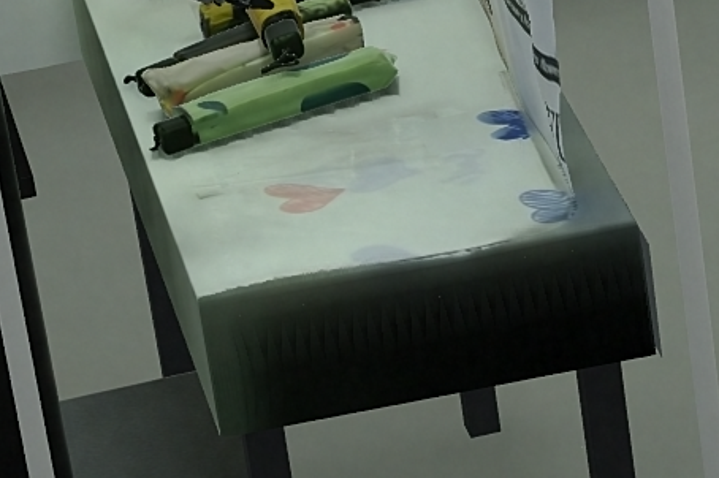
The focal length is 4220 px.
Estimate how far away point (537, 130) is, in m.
4.371
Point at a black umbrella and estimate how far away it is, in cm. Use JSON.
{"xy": [276, 32], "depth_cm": 449.0}
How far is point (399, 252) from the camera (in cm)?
415.7
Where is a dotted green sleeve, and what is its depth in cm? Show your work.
Location: (206, 114)
Edge pixels: (190, 123), (395, 60)
Span in pixels = √((395 - 190)² + (123 - 60)²) = 214 px
True span ≈ 23.9 cm
Distance = focal length · true span / span in pixels = 4220 · 23.9 / 214 = 471.3 cm
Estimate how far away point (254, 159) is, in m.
4.406
